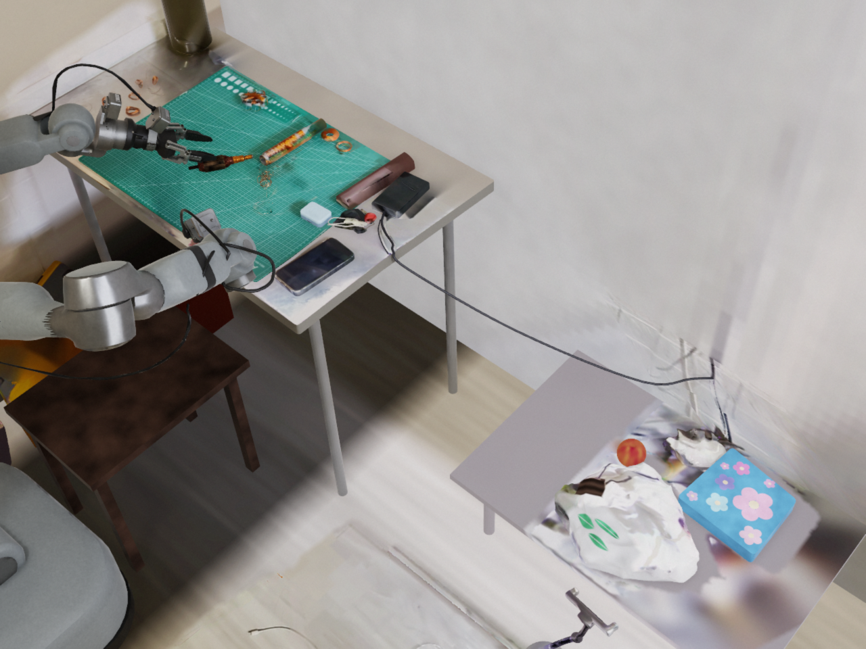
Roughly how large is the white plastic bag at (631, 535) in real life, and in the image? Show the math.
Real size ≈ 26.8 cm
Endpoints: (599, 469), (653, 581)
Size in pixels = √((653 - 599)² + (581 - 469)²) = 124 px
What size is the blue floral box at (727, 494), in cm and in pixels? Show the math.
Real size ≈ 19.8 cm
Endpoints: (701, 474), (775, 531)
Size in pixels = √((775 - 701)² + (531 - 474)²) = 93 px
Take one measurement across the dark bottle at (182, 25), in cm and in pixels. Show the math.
Real size ≈ 10.2 cm
Endpoints: (167, 29), (208, 20)
Size in pixels = √((208 - 167)² + (29 - 20)²) = 42 px
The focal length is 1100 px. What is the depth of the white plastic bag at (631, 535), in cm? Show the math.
Depth = focal length × real size / size in pixels = 1100 × 26.8 / 124 = 237.7 cm
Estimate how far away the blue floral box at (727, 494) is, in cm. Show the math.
Depth = focal length × real size / size in pixels = 1100 × 19.8 / 93 = 234.2 cm
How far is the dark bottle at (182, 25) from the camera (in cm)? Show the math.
Depth = focal length × real size / size in pixels = 1100 × 10.2 / 42 = 267.1 cm
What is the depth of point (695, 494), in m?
2.413
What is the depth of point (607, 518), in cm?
234.3
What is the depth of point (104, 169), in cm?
249.0
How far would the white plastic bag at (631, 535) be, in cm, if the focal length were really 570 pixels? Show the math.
Depth = focal length × real size / size in pixels = 570 × 26.8 / 124 = 123.2 cm
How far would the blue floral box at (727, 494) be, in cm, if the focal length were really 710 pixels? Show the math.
Depth = focal length × real size / size in pixels = 710 × 19.8 / 93 = 151.2 cm
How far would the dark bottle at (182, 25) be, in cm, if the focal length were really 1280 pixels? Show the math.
Depth = focal length × real size / size in pixels = 1280 × 10.2 / 42 = 310.9 cm
